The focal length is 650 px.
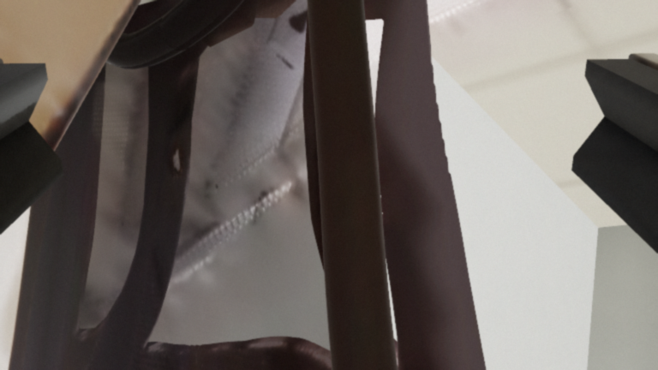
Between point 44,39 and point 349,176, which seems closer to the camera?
point 44,39

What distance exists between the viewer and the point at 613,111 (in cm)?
10.7

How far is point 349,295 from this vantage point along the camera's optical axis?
0.349 meters

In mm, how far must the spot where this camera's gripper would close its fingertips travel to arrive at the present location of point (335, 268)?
235

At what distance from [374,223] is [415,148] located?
8.4cm

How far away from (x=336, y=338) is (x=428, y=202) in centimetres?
11.3

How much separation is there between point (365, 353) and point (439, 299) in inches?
2.98

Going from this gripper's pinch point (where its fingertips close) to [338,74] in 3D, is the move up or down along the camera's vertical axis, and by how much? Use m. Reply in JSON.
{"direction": "up", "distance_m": 0.047}

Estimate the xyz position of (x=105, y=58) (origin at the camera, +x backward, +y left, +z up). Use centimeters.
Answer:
(-27.2, 9.3, 5.3)

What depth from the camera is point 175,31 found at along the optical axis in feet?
1.869

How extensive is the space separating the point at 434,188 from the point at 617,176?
1.023ft

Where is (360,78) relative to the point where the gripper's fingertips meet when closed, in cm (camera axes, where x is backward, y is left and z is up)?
(-25.9, -2.1, 4.5)

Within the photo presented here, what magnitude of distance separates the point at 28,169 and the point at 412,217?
328 millimetres

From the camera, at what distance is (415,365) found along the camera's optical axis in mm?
398

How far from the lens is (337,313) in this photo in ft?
1.144

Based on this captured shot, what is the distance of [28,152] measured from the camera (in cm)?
10.8

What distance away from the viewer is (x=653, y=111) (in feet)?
0.290

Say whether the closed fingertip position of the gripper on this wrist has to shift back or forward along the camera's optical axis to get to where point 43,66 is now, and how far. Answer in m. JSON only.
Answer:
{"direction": "back", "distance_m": 0.022}

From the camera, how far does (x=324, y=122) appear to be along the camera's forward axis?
384 mm

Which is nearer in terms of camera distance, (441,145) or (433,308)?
(433,308)

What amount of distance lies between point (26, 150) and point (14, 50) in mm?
141

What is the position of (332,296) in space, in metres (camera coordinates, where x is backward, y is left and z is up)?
(-0.355, -0.002, -0.061)

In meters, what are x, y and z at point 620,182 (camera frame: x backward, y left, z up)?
(-0.100, -0.045, 0.000)

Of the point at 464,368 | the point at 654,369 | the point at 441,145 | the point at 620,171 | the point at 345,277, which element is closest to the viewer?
the point at 620,171

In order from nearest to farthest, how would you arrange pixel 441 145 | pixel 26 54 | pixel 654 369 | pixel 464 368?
pixel 26 54, pixel 464 368, pixel 441 145, pixel 654 369

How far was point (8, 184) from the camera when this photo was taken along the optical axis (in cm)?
9.9

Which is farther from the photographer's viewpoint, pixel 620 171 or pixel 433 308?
pixel 433 308
